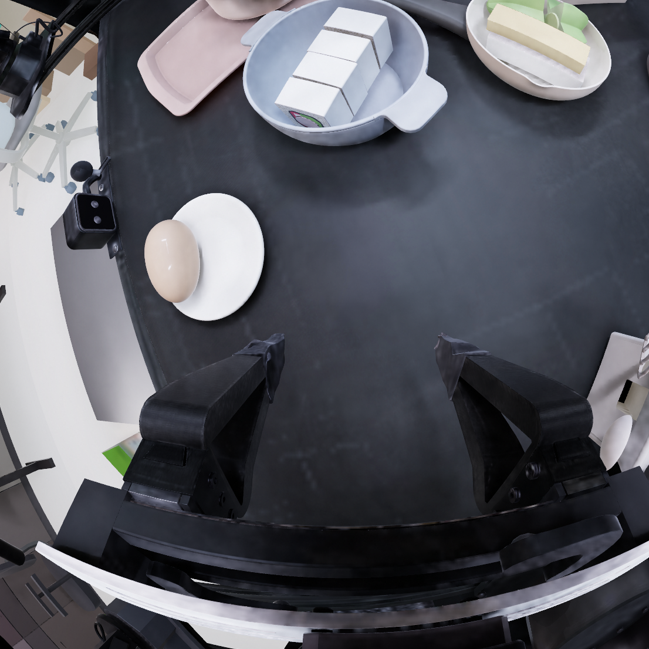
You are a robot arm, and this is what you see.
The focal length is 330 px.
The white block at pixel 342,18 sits 20cm from the gripper's fingertips.
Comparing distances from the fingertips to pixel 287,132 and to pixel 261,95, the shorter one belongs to pixel 287,132.
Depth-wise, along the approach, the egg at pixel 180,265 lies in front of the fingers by 7cm.
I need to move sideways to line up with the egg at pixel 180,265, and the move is 12cm left.
